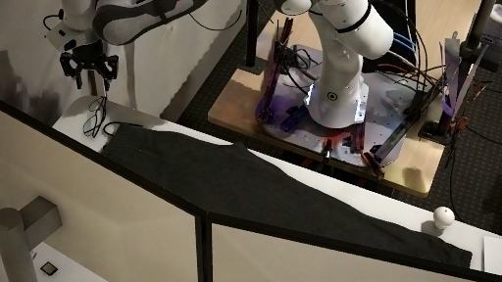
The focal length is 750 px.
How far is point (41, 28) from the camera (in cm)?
209.5
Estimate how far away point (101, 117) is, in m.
1.967
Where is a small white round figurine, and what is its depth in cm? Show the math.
Location: (446, 214)
Edges: (433, 218), (454, 218)
Size in the image = 454 - 433 = 21 px
Physical size: about 4.8 cm
Depth = focal length * physical size / size in the image = 750 * 4.8 / 21 = 171.4 cm
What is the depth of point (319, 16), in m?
1.964
